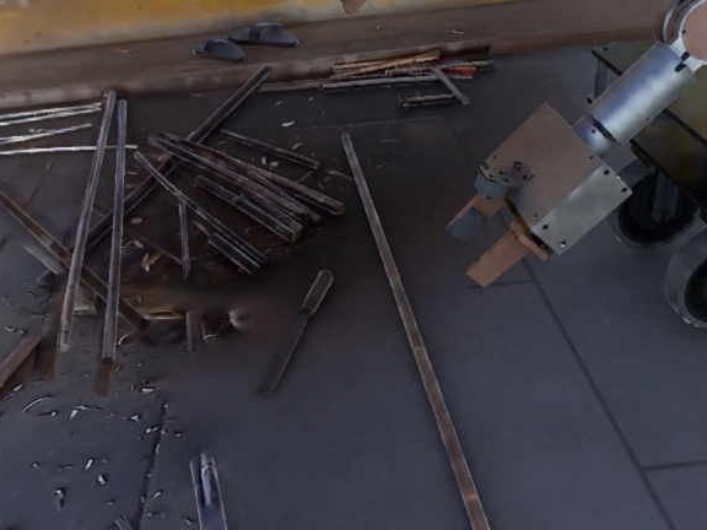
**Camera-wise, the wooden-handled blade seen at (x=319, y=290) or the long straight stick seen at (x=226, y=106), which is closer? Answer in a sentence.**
The wooden-handled blade is closest.

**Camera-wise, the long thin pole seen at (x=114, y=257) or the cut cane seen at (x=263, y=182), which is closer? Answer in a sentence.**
The long thin pole is closest.

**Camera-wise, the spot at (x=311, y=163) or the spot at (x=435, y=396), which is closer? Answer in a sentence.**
The spot at (x=435, y=396) is closest.

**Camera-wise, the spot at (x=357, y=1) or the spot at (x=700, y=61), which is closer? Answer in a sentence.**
The spot at (x=700, y=61) is closest.

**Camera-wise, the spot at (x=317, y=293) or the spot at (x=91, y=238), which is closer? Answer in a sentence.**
The spot at (x=317, y=293) is closest.

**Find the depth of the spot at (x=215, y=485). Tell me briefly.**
Maybe 1.07m.

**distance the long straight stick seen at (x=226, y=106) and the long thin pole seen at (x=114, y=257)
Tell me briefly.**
Looks like 0.84m.

